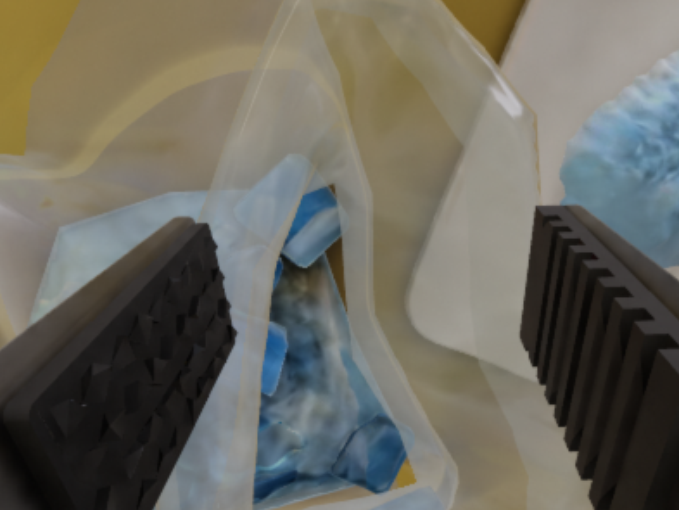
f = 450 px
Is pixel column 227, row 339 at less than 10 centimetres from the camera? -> Yes.
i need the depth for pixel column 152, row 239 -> I'd say 6.3 centimetres.
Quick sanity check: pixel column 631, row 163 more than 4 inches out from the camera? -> Yes.
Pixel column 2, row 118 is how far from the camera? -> Pixel column 2, row 118 sits about 18.4 centimetres away.
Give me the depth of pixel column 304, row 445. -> I'd say 19.9 centimetres.
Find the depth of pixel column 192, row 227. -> I'd say 6.8 centimetres.
